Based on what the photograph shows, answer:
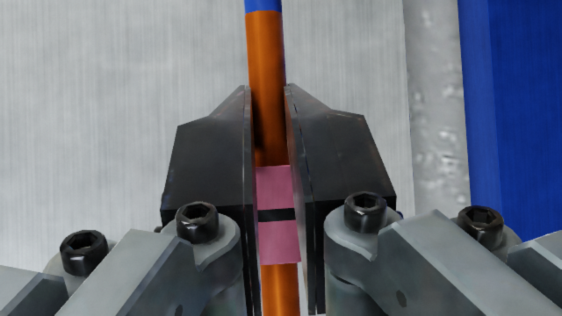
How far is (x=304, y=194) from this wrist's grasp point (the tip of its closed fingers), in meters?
0.06

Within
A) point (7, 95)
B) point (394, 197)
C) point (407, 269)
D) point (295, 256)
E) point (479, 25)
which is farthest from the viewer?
point (479, 25)

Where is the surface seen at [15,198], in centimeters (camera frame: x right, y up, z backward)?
(-8.0, -1.2, -18.5)

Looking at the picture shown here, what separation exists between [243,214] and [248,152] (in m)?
0.01

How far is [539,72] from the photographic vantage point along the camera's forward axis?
0.22m

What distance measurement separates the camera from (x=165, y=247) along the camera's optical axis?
61 millimetres

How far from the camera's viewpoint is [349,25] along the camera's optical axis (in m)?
0.20

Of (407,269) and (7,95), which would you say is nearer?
(407,269)

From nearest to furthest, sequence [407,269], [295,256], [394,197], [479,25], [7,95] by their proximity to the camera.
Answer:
[407,269], [394,197], [295,256], [7,95], [479,25]

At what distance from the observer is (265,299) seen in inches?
5.12

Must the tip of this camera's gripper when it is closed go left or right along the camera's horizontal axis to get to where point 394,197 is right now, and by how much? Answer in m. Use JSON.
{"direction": "right", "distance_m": 0.019}

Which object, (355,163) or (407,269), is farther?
(355,163)

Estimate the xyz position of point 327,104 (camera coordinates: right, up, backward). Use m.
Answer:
(0.016, 0.018, -0.203)

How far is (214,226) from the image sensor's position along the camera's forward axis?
73mm

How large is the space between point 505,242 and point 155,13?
0.15 m

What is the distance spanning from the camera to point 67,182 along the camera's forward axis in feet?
0.62

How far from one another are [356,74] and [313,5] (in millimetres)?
27

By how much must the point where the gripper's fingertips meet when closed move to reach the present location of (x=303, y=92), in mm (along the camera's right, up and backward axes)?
(8, -1, 15)

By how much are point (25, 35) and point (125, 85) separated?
0.108 ft

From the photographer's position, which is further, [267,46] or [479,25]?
[479,25]

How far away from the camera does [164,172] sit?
0.19 metres

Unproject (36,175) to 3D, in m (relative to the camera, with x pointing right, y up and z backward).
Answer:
(-0.074, -0.005, -0.186)

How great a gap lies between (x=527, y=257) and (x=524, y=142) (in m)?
0.17

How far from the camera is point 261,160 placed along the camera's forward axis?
0.426 feet

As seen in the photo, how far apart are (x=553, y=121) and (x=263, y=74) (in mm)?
132

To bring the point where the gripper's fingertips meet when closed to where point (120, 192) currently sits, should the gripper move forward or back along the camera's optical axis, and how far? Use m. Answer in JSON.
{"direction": "forward", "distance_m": 0.050}

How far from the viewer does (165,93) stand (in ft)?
0.64
